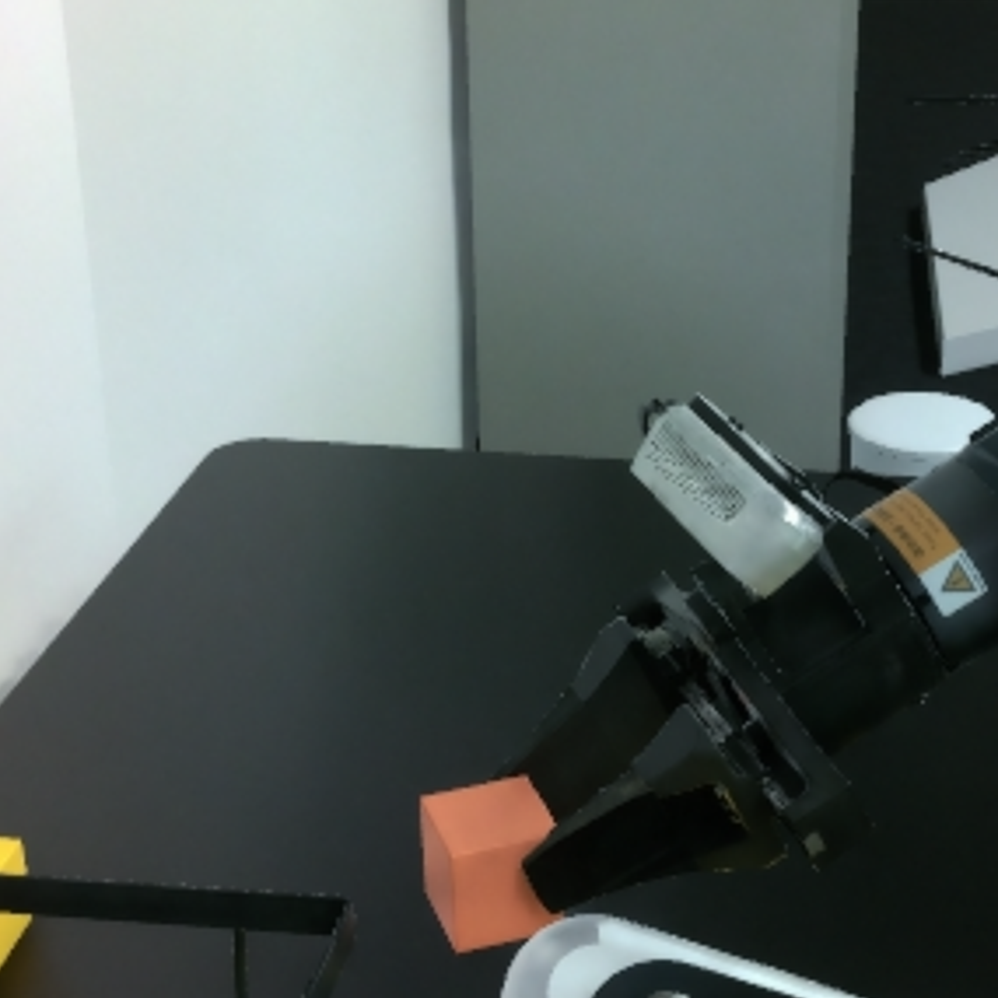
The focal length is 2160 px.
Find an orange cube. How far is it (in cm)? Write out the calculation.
Pixel: (488, 894)
Edges: (476, 786), (508, 941)
Span in pixels = √((508 - 476)² + (941 - 786)²) = 158 px
True span ≈ 4.8 cm
Distance from the camera = focal length · true span / span in pixels = 2160 · 4.8 / 158 = 65.6 cm
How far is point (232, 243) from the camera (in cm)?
165.3
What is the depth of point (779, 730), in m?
0.62
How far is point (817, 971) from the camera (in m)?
0.77
